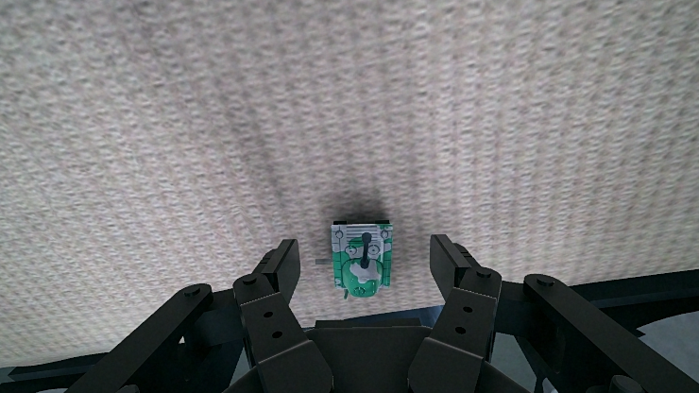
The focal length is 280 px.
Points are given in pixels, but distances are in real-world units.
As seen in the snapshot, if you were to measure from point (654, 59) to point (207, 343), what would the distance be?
0.741 ft

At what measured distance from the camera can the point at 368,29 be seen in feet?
0.406

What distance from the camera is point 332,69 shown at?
0.132 m

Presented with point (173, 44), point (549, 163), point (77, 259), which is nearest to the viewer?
point (173, 44)

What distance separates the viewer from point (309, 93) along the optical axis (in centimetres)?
13.7

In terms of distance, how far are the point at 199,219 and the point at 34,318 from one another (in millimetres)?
180

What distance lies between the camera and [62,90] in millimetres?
139

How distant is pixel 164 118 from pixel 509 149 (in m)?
0.182

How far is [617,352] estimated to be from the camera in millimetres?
64

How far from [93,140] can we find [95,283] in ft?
0.375

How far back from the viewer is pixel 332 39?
126 mm

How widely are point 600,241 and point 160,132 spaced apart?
271mm

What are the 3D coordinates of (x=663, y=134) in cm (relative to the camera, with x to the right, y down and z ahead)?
(16.6, -3.3, 14.4)

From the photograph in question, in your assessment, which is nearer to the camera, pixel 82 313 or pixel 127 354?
pixel 127 354

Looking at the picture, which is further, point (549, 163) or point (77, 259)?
point (77, 259)

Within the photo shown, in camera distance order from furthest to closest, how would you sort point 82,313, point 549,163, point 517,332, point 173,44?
1. point 82,313
2. point 549,163
3. point 173,44
4. point 517,332

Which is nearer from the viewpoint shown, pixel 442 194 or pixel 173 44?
pixel 173 44

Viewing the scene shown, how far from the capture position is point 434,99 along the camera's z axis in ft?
0.451

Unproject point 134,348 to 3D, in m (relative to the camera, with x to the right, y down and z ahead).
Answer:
(-0.057, 0.040, 0.074)

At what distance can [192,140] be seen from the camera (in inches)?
5.90

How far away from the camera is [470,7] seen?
0.119 m

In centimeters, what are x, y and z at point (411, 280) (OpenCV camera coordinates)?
(4.4, 5.9, 19.6)

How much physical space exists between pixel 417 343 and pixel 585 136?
0.484ft
